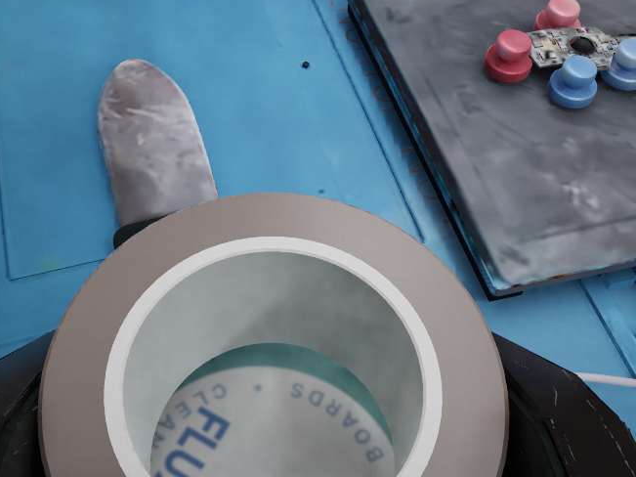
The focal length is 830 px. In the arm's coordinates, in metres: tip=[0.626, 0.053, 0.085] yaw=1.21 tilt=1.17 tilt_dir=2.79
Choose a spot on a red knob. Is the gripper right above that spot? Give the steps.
Red knob: pixel (555, 15)
Where the gripper would land: (271, 403)
Offset right in the picture ≈ 0.089 m
Offset up in the picture ≈ 0.148 m
Picture right, in the arm's axes = (cos(yaw), sin(yaw)) = (cos(1.21), sin(1.21)) = (0.353, 0.936)
Picture up, in the arm's axes = (-sin(yaw), cos(yaw)) = (-0.936, 0.353)
Move = offset right · picture right + offset up · picture up = 0.089 · (0.353, 0.936) + 0.148 · (-0.936, 0.353) = (-0.107, 0.136) m
Goal = tip + move = (0.626, 0.053) + (-0.107, 0.136) = (0.519, 0.189) m
Length of the move = √((-0.107)² + 0.136²) = 0.173 m
Lined up (within 0.02 m)? 0.173 ≥ 0.02, so no
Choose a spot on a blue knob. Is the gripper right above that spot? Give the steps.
Blue knob: pixel (570, 83)
Where the gripper would land: (271, 403)
Offset right in the picture ≈ 0.088 m
Offset up in the picture ≈ 0.121 m
Picture right, in the arm's axes = (cos(yaw), sin(yaw)) = (cos(1.21), sin(1.21)) = (0.353, 0.936)
Picture up, in the arm's axes = (-sin(yaw), cos(yaw)) = (-0.936, 0.353)
Move = offset right · picture right + offset up · picture up = 0.088 · (0.353, 0.936) + 0.121 · (-0.936, 0.353) = (-0.082, 0.125) m
Goal = tip + move = (0.626, 0.053) + (-0.082, 0.125) = (0.544, 0.178) m
Length of the move = √((-0.082)² + 0.125²) = 0.149 m
Lined up (within 0.02 m)? 0.149 ≥ 0.02, so no
